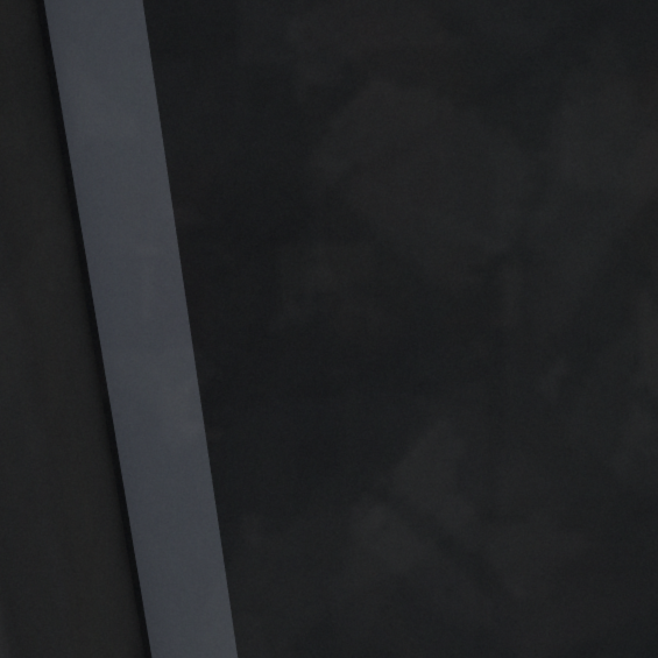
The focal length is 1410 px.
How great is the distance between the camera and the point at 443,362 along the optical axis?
41.5cm

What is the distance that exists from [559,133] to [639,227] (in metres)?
0.037

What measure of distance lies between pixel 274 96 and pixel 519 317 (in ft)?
0.317

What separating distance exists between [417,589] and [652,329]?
107 millimetres

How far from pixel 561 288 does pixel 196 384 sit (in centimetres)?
11.0

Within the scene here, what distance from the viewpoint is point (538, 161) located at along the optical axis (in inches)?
15.68

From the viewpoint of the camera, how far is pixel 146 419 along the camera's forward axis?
414 mm

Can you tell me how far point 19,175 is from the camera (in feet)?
1.040

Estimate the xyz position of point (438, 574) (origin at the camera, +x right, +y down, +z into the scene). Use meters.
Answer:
(0.034, 0.075, 0.437)

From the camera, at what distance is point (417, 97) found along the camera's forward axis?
0.390 m

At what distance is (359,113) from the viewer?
0.390 metres

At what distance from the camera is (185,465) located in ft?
1.375

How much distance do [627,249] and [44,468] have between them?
0.614ft

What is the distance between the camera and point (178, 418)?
0.414 m

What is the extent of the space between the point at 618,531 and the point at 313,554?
0.308ft

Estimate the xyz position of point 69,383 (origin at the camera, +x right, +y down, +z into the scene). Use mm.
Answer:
(-65, 14, 353)

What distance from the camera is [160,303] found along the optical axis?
1.322 ft

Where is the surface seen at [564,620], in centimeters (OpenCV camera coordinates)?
(7.3, 9.1, 44.5)
